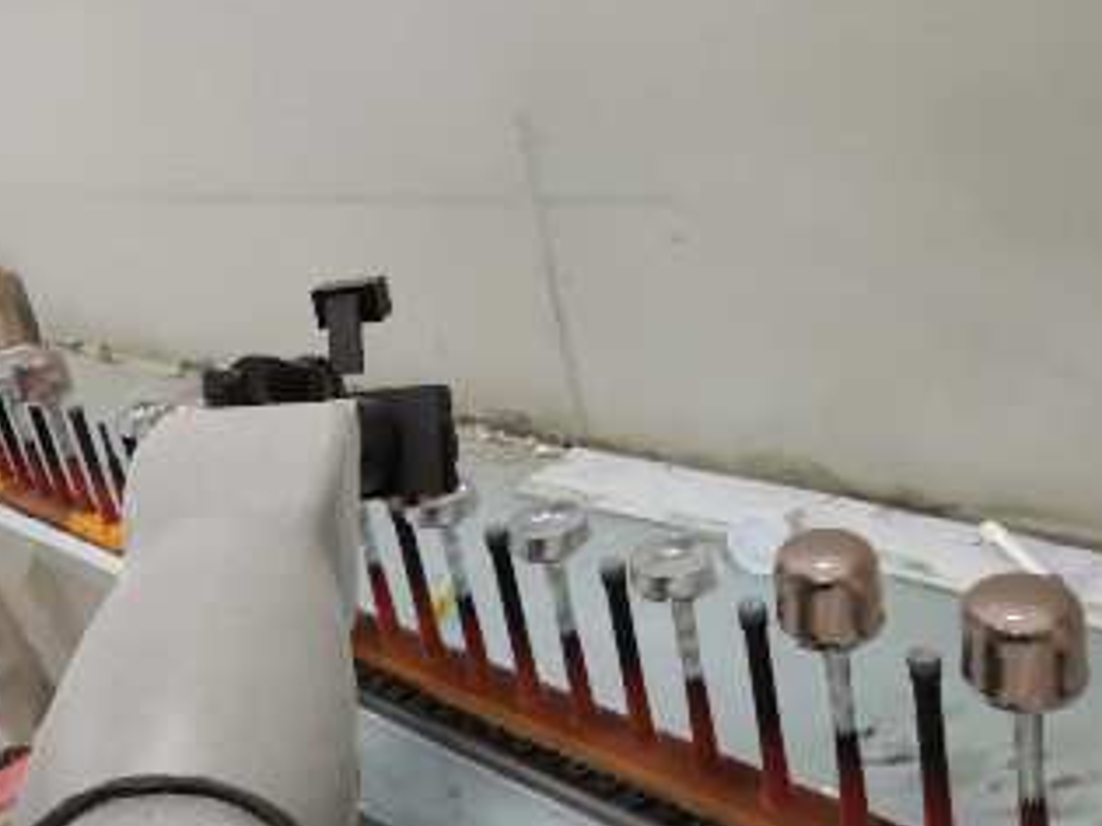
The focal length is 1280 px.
**Question:** Depth reading at the bronze cap seen at column 834, row 579? [m]
**Answer:** 0.634 metres

**Question:** Depth reading at the white round holder seen at column 753, row 537? [m]
**Answer:** 1.055 metres

**Question:** Please work out how wide the bronze cap seen at column 834, row 579 is. [m]
**Answer:** 0.052 metres

